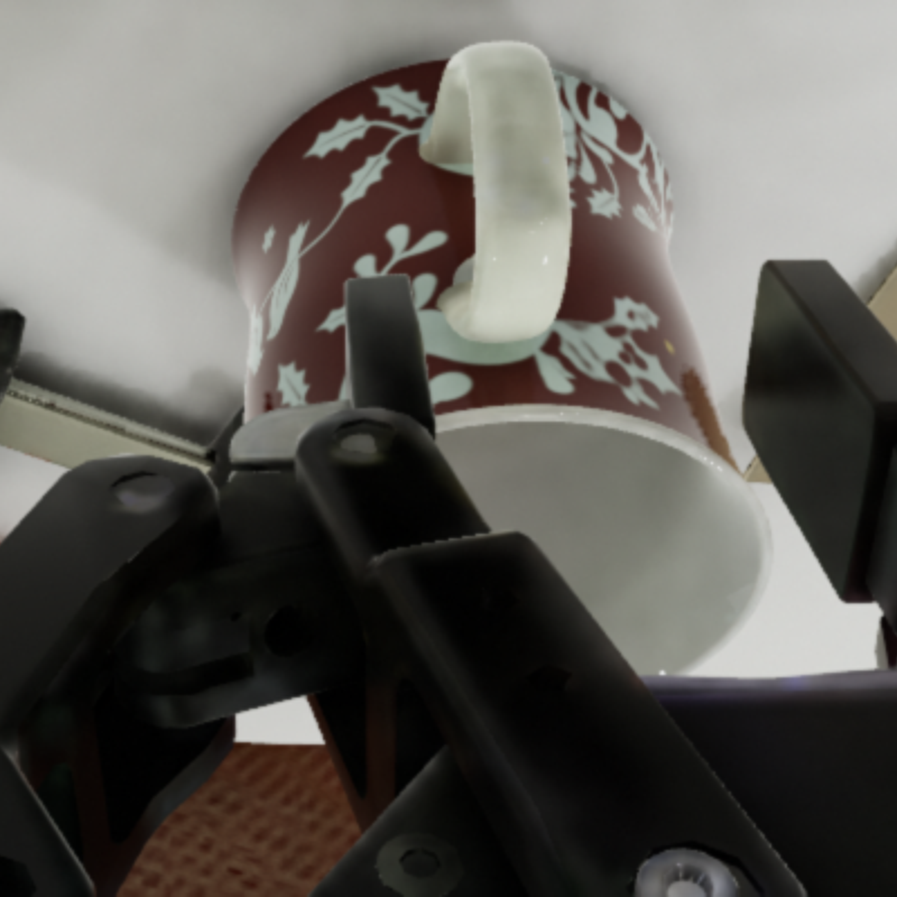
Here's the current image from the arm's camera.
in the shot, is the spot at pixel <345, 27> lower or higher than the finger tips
Higher.

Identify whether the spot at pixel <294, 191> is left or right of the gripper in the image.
left

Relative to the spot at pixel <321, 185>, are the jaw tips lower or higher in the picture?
Lower.

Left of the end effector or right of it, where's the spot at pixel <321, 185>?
left

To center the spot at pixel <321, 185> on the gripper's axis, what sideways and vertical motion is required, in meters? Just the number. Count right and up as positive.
[-0.026, -0.018]

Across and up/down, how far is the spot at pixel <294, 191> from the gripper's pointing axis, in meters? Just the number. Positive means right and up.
[-0.031, -0.022]

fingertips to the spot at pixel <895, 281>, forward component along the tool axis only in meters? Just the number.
0.140

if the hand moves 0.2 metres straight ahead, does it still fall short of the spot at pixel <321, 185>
No.

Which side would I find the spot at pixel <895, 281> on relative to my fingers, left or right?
right

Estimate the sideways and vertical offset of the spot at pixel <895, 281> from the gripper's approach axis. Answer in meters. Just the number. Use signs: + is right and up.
[0.099, -0.051]

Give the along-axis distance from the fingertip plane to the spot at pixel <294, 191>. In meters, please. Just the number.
0.113

